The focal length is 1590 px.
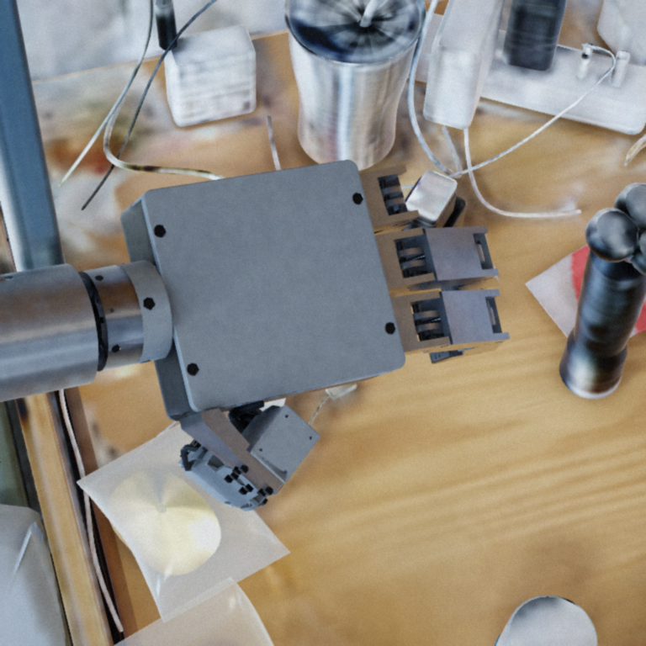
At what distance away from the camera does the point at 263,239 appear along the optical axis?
0.675 metres

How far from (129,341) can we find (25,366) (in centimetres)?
4.5

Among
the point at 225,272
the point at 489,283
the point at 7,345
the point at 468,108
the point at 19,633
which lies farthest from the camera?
the point at 468,108

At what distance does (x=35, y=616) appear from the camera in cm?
94.0

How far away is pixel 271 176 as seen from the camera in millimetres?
682

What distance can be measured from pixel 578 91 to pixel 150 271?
48.1 cm

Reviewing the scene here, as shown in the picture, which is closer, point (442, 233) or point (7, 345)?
point (7, 345)

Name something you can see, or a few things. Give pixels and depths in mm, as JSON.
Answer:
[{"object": "steel tumbler", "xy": [365, 131], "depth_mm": 1002}, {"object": "dark grey gadget", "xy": [606, 237], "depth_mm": 839}, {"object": "white cord", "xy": [505, 214], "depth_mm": 1017}, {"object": "thin cord", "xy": [153, 168], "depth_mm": 974}, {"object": "white power adapter", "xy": [202, 76], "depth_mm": 1017}, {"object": "curved light grey cord", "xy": [427, 150], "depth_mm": 978}]

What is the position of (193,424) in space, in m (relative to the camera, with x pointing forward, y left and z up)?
(0.651, 0.053, -0.042)

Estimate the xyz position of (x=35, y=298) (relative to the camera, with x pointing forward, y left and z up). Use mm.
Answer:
(623, 113, 10)

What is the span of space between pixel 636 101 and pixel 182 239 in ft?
1.575

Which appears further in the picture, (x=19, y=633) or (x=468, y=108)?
(x=468, y=108)

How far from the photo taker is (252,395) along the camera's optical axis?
660 millimetres

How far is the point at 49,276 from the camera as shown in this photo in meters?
0.633

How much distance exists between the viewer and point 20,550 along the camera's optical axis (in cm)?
96.3

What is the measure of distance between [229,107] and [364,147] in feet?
0.326

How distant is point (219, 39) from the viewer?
1.021 meters

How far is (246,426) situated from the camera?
2.245 ft
